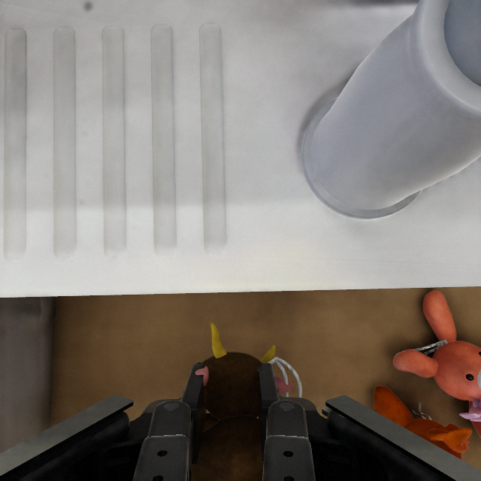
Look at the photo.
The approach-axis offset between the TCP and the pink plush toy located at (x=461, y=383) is 31 millimeters.
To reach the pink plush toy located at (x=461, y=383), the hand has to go right.
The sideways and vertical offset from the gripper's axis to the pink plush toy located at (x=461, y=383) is 120 millimeters right and 13 millimeters down.
